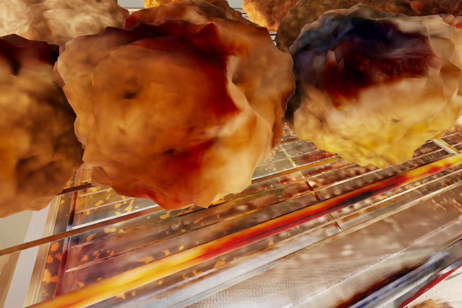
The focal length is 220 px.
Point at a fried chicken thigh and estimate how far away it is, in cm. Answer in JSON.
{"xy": [387, 76], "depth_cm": 8.4}
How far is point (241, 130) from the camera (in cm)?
6.7
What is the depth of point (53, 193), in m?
0.077
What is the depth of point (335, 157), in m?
0.129
